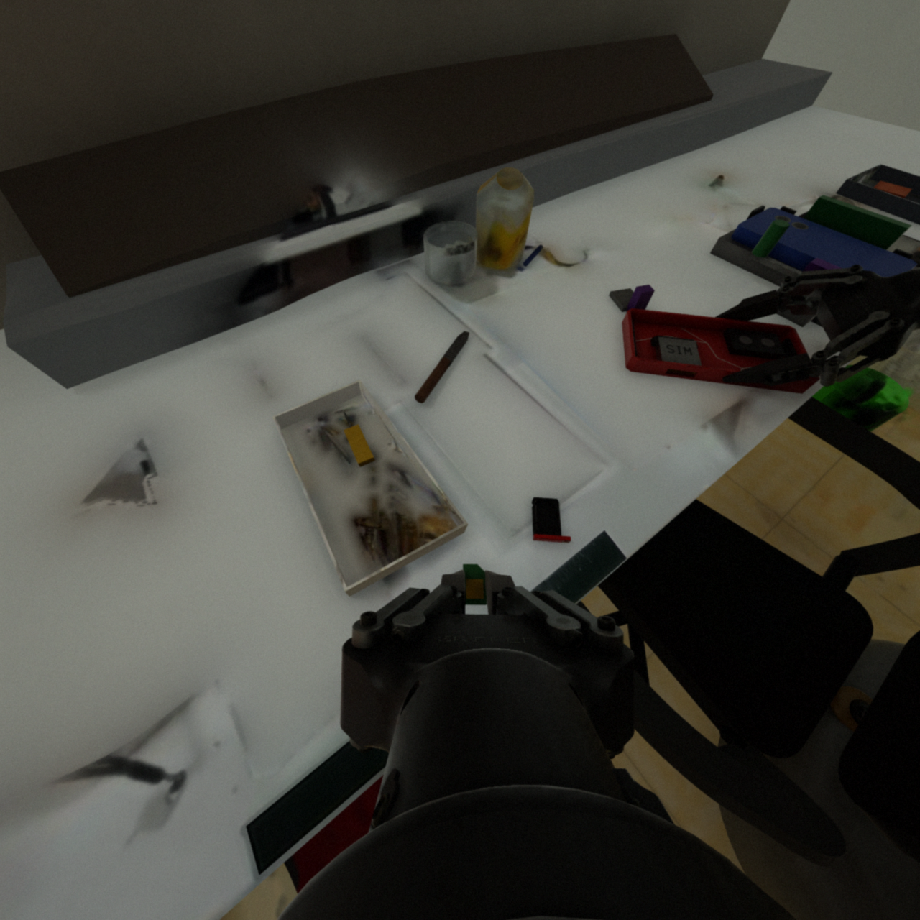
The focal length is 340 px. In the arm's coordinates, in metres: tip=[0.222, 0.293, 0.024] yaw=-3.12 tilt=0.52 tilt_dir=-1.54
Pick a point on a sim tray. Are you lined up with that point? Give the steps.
Sim tray: at (541, 523)
Going straight down, the gripper lands at: (473, 581)
Offset right in the picture ≈ 0.053 m
Offset up in the picture ≈ 0.044 m
Picture right, in the arm's axes = (cos(yaw), sin(yaw)) = (cos(-3.12), sin(-3.12)) = (-1.000, -0.022)
Picture up, in the arm's axes = (-sin(yaw), cos(yaw)) = (0.022, -1.000)
Move = offset right * picture right + offset up * picture up = 0.053 * (-1.000, -0.022) + 0.044 * (0.022, -1.000) = (-0.052, -0.045) m
Target = tip + move = (0.222, 0.293) + (-0.052, -0.045) = (0.170, 0.248) m
Length of the move = sqrt((-0.052)^2 + (-0.045)^2) = 0.069 m
Lined up (within 0.02 m)? 0.069 >= 0.02, so no
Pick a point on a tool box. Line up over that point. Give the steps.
Tool box: at (378, 541)
Going straight down, the gripper lands at: (473, 581)
Offset right in the picture ≈ -0.071 m
Offset up in the picture ≈ 0.028 m
Picture right, in the arm's axes = (cos(yaw), sin(yaw)) = (cos(-3.12), sin(-3.12)) = (-1.000, -0.022)
Picture up, in the arm's axes = (-sin(yaw), cos(yaw)) = (0.022, -1.000)
Move = offset right * picture right + offset up * picture up = -0.071 * (-1.000, -0.022) + 0.028 * (0.022, -1.000) = (0.072, -0.026) m
Target = tip + move = (0.222, 0.293) + (0.072, -0.026) = (0.294, 0.267) m
Length of the move = sqrt(0.072^2 + (-0.026)^2) = 0.077 m
Lined up before moving (within 0.02 m)? 0.077 >= 0.02, so no
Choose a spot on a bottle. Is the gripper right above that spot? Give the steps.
Bottle: at (503, 227)
Going straight down, the gripper lands at: (473, 581)
Offset right in the picture ≈ 0.036 m
Offset up in the picture ≈ 0.382 m
Picture right, in the arm's axes = (cos(yaw), sin(yaw)) = (cos(-3.12), sin(-3.12)) = (-1.000, -0.022)
Picture up, in the arm's axes = (-sin(yaw), cos(yaw)) = (0.022, -1.000)
Move = offset right * picture right + offset up * picture up = 0.036 * (-1.000, -0.022) + 0.382 * (0.022, -1.000) = (-0.028, -0.383) m
Target = tip + move = (0.222, 0.293) + (-0.028, -0.383) = (0.194, -0.090) m
Length of the move = sqrt((-0.028)^2 + (-0.383)^2) = 0.384 m
Lined up (within 0.02 m)? 0.384 >= 0.02, so no
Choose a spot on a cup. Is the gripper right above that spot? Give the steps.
Cup: at (451, 267)
Going straight down, the gripper lands at: (473, 581)
Offset right in the picture ≈ -0.025 m
Offset up in the picture ≈ 0.363 m
Picture right, in the arm's axes = (cos(yaw), sin(yaw)) = (cos(-3.12), sin(-3.12)) = (-1.000, -0.022)
Picture up, in the arm's axes = (-sin(yaw), cos(yaw)) = (0.022, -1.000)
Move = offset right * picture right + offset up * picture up = -0.025 * (-1.000, -0.022) + 0.363 * (0.022, -1.000) = (0.033, -0.362) m
Target = tip + move = (0.222, 0.293) + (0.033, -0.362) = (0.255, -0.069) m
Length of the move = sqrt(0.033^2 + (-0.362)^2) = 0.364 m
Lined up (within 0.02 m)? 0.364 >= 0.02, so no
